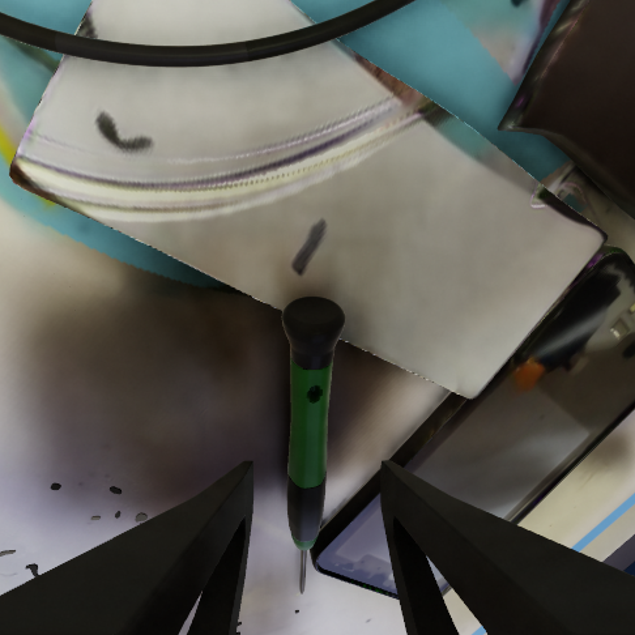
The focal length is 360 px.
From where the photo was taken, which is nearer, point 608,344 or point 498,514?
point 608,344

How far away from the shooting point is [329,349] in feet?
0.329

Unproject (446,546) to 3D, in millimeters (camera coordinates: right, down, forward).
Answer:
(21, 36, 71)

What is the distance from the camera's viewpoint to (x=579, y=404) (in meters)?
0.161

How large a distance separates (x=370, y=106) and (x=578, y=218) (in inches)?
3.03

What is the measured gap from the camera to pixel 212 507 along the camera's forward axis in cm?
7.5

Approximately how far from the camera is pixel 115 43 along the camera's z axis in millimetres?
65

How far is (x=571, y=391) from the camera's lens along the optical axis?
0.156 m

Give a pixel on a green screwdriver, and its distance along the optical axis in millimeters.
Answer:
[311,350], 98 millimeters

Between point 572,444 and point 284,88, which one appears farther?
point 572,444

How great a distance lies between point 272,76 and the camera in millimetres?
78

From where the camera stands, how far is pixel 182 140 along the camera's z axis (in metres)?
0.080

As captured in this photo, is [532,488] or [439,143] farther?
[532,488]

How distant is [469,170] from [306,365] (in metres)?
0.071

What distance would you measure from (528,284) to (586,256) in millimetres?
21

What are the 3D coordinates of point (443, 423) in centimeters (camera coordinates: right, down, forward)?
(4.5, 3.4, 14.4)

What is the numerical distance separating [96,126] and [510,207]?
11.4 cm

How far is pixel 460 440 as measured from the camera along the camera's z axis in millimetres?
153

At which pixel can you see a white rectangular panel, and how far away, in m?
[337,133], 0.087 m
